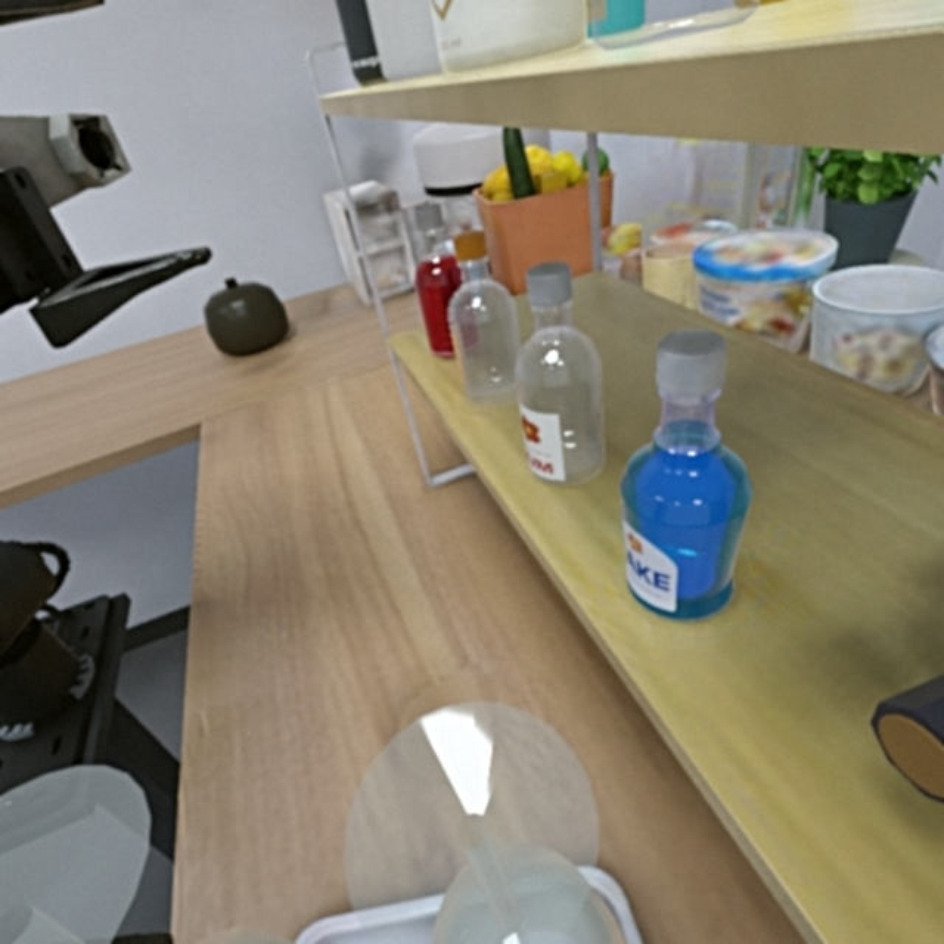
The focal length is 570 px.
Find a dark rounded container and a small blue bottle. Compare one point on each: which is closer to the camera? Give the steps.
Dark rounded container: pixel (242, 334), depth ≈ 94.4 cm
Small blue bottle: pixel (689, 480), depth ≈ 17.6 cm
Compare the depths: 17.6 < 94.4
Closer to the camera: small blue bottle
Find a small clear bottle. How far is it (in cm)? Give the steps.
Pixel: (577, 455)
Opposite edges: (517, 399), (601, 388)
Span in pixels = √((601 − 517)² + (399 − 388)²) = 85 px
Real span ≈ 3.8 cm
Distance from the camera = focal length × real span / span in pixels = 570 × 3.8 / 85 = 25.5 cm
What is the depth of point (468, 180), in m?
0.982
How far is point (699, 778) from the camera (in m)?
0.169
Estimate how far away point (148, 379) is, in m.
0.978
